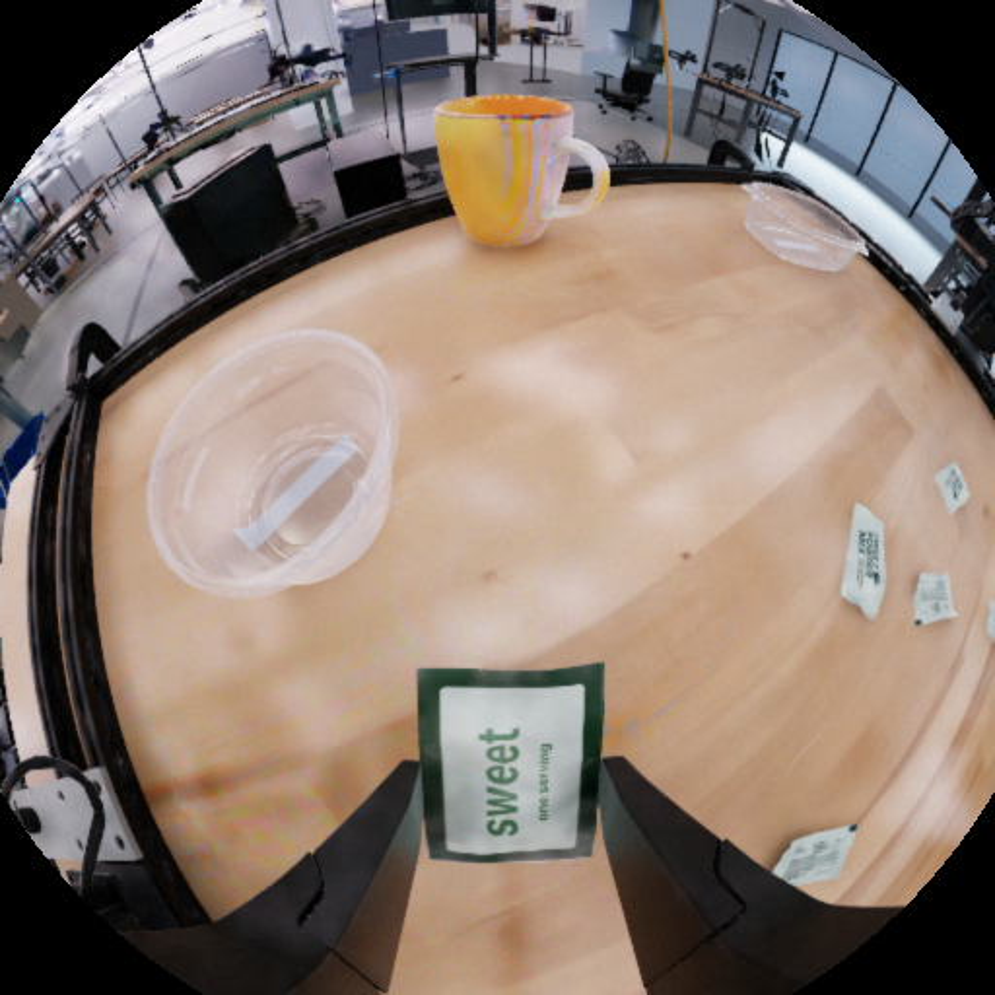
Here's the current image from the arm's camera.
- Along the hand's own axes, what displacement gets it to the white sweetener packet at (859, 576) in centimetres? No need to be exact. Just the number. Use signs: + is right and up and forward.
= [+19, +1, +7]
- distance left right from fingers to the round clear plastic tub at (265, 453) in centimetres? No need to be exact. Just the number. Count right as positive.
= -12
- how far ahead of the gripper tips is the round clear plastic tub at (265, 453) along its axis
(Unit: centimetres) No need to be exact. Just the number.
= 11
